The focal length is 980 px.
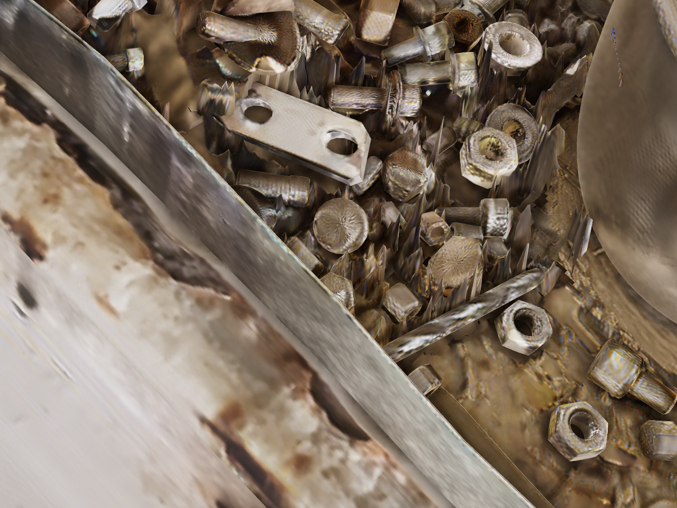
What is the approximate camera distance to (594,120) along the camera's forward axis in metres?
0.255

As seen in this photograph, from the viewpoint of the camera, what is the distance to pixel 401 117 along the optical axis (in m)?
0.302

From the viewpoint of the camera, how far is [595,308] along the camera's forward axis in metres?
0.290

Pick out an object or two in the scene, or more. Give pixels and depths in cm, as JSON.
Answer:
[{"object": "hex bolt", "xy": [625, 365], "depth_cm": 26.9}, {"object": "steel nut", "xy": [503, 325], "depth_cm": 27.4}]

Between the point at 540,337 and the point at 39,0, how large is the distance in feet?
0.548

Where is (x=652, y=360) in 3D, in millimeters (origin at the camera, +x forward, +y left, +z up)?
(285, -92, -31)

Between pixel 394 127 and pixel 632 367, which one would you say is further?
pixel 394 127

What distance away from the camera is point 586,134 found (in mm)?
263

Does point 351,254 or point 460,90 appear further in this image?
point 460,90

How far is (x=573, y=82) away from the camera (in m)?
0.315

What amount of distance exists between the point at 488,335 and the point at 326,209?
60 millimetres

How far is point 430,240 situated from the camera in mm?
278

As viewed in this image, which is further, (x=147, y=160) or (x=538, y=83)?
(x=538, y=83)

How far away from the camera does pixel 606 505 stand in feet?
0.853

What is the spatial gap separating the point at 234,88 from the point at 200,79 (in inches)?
0.44

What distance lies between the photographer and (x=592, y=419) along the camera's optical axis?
0.262 meters

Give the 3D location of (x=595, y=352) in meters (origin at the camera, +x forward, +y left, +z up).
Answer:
(0.285, -0.075, -0.029)

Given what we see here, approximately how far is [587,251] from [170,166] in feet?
0.423
